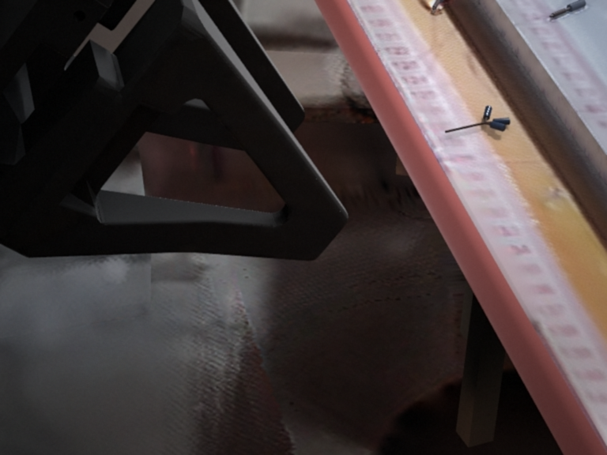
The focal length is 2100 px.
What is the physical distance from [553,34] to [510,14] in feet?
0.060

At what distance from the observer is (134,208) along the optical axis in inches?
18.67

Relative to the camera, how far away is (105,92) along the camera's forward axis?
17.41 inches

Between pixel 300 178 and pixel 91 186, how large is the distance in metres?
0.050

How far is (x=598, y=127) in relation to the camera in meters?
0.639

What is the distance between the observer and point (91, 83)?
1.454 feet

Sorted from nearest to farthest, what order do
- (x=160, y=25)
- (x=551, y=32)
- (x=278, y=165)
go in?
(x=160, y=25), (x=278, y=165), (x=551, y=32)

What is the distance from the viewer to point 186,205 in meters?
0.483

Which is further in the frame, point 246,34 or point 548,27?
point 548,27

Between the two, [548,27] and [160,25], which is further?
[548,27]

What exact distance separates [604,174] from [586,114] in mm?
21

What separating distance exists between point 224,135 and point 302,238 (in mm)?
55

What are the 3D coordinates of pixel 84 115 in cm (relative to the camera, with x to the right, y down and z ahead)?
(-4.6, -2.4, 44.4)

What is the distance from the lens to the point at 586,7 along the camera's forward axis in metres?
0.705

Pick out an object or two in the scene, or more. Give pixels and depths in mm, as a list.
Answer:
- beaded wire (495, 125): 660 mm

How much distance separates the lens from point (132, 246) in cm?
47.3

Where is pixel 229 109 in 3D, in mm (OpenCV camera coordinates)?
(-16, -26, 459)

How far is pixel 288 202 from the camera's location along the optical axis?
1.590 ft
